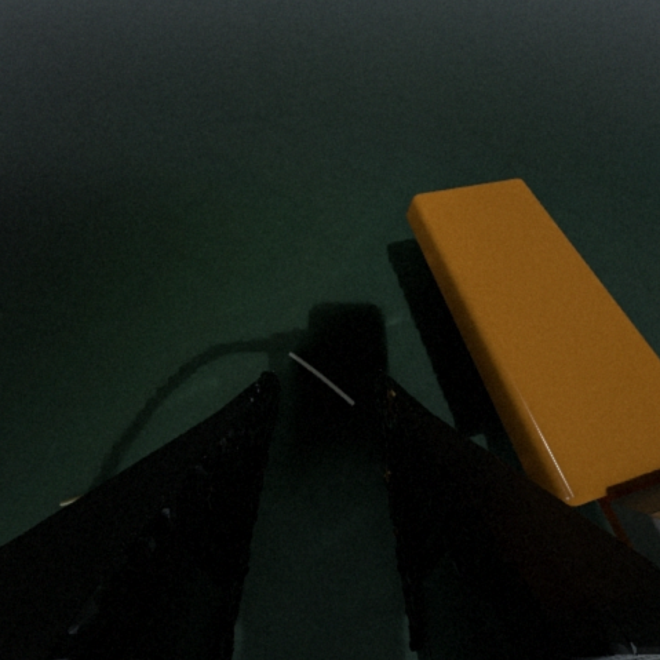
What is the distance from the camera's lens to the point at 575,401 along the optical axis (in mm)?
65

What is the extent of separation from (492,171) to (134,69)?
344 mm

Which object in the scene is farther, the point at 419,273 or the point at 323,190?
the point at 323,190

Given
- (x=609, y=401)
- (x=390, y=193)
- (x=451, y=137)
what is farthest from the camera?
(x=451, y=137)

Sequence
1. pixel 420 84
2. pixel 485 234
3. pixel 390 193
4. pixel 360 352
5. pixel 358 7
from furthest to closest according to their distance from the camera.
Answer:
pixel 358 7
pixel 420 84
pixel 390 193
pixel 360 352
pixel 485 234

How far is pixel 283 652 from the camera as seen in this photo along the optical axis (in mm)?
84

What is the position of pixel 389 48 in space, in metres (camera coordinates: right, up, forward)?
(0.066, 0.309, 0.237)

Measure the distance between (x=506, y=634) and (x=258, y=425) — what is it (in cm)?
6.7

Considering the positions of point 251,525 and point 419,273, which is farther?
point 419,273

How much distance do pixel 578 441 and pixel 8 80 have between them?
46.7 cm

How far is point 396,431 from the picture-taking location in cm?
7.2

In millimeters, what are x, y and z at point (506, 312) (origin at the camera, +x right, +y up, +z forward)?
(60, 6, 75)

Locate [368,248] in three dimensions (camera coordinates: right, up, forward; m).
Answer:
(0.026, 0.054, 0.145)

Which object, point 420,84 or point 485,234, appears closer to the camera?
point 485,234

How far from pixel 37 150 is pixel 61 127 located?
0.030 metres

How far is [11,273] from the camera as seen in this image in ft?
0.454

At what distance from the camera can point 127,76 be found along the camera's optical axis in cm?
21.3

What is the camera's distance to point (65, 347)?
0.123 m

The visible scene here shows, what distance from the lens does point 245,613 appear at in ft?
0.288

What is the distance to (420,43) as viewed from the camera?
0.795 ft

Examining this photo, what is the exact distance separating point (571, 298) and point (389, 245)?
94mm

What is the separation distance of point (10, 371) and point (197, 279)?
98 millimetres

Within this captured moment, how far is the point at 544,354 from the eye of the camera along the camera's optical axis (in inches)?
2.74
